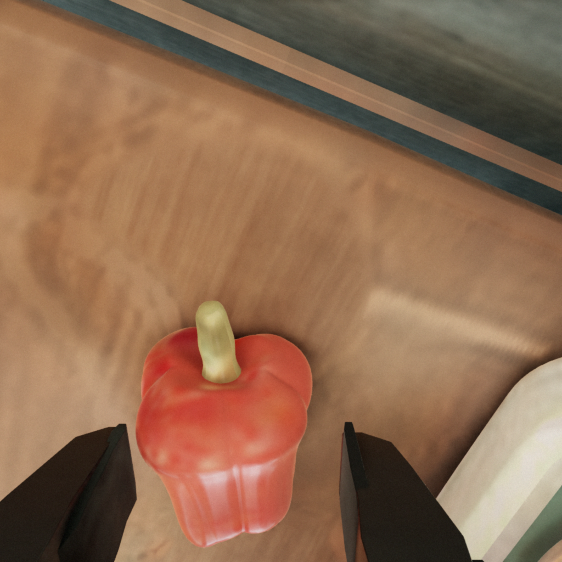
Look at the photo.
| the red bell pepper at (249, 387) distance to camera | 11.2 cm |
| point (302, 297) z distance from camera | 14.0 cm |
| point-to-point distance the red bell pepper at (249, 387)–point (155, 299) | 4.6 cm |
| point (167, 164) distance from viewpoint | 12.4 cm |
